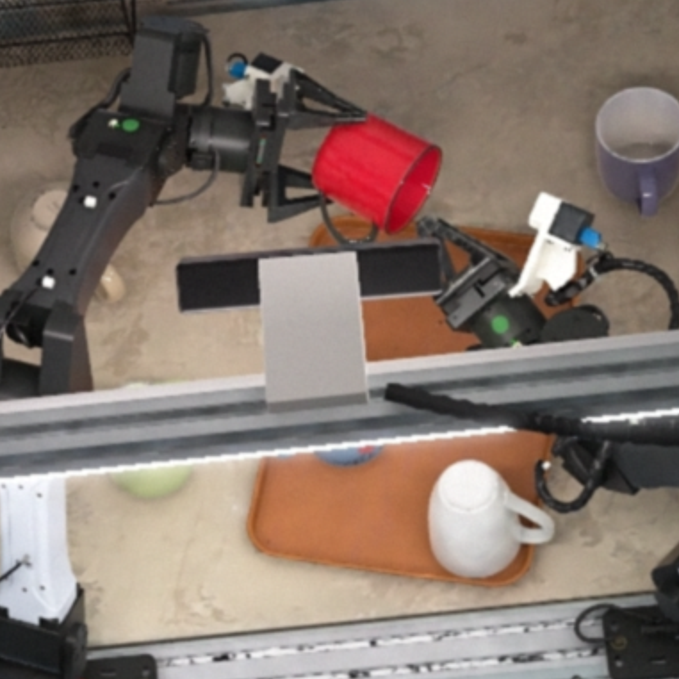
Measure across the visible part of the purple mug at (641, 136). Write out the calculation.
Physical size ≈ 12.3 cm
Edge pixels: (641, 87), (641, 215)
Size in the image = 215 − 87 = 128 px
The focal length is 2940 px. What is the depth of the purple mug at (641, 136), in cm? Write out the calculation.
Depth = focal length × physical size ÷ size in the image = 2940 × 12.3 ÷ 128 = 282.5 cm
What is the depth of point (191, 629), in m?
2.730
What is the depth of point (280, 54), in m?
3.013
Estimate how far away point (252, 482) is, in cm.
279.2
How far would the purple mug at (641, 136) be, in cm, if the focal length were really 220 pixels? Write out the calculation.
Depth = focal length × physical size ÷ size in the image = 220 × 12.3 ÷ 128 = 21.1 cm
